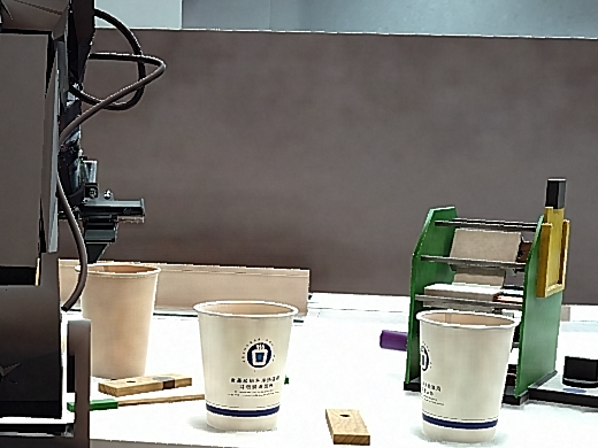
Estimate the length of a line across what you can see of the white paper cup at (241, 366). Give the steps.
Physical size ≈ 6.1 cm
Edge pixels: (202, 366), (286, 366)
Apparent size = 286 − 202 = 84 px
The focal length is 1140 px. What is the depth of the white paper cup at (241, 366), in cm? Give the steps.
Depth = focal length × physical size ÷ apparent size = 1140 × 6.1 ÷ 84 = 82.8 cm
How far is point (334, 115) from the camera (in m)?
1.404
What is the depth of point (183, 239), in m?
1.456
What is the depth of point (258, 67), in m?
1.404
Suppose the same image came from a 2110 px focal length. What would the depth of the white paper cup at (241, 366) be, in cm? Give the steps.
Depth = focal length × physical size ÷ apparent size = 2110 × 6.1 ÷ 84 = 153.2 cm
